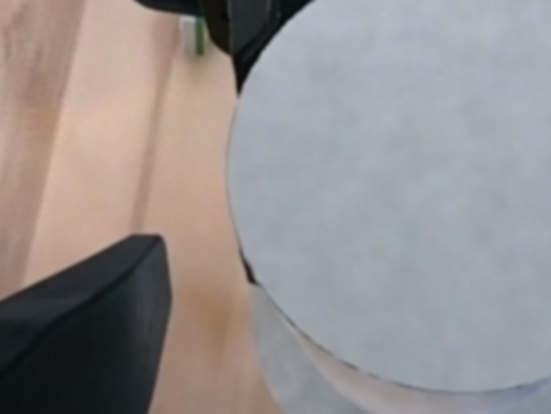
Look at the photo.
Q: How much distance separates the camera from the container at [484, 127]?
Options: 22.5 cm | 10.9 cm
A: 10.9 cm
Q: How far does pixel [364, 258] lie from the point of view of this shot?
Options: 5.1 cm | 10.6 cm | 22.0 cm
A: 10.6 cm
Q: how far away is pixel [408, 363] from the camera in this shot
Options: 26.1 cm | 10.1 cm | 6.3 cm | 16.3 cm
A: 10.1 cm
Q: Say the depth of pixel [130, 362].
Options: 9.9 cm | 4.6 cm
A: 9.9 cm
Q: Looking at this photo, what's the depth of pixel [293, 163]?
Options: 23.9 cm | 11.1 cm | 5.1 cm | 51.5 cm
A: 11.1 cm
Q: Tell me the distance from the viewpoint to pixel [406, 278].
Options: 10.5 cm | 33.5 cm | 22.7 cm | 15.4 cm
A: 10.5 cm
